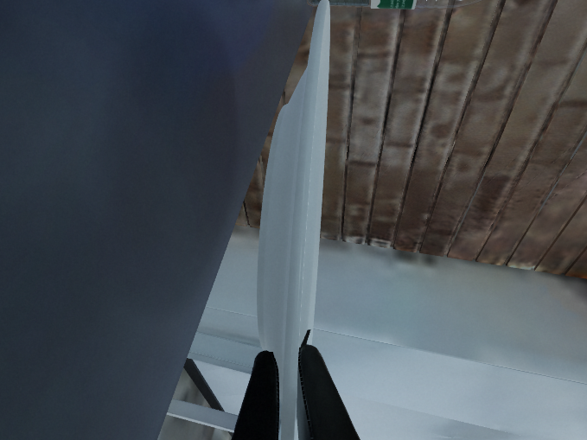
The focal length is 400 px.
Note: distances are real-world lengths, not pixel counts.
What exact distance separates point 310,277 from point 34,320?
4.63 inches

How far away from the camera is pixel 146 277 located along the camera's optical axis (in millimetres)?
187

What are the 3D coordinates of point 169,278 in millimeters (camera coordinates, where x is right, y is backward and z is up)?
(-65, -212, -28)

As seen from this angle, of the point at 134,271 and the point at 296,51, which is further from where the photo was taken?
the point at 296,51

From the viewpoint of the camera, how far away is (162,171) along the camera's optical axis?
182mm

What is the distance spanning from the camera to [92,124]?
12.9 centimetres

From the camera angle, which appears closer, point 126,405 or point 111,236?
point 111,236

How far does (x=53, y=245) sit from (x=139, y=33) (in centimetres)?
8.4

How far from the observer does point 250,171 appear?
32.9 cm

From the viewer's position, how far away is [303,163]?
7.3cm

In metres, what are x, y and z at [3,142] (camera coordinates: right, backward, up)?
(-0.076, -0.097, 0.021)

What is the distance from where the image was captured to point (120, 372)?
180mm

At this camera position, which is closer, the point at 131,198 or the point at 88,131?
the point at 88,131

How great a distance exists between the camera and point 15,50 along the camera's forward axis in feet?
0.308

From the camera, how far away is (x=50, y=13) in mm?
101

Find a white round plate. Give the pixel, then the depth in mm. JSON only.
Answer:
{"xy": [299, 244], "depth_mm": 73}

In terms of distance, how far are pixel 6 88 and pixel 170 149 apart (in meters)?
0.093

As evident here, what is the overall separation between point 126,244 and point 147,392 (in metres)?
0.086
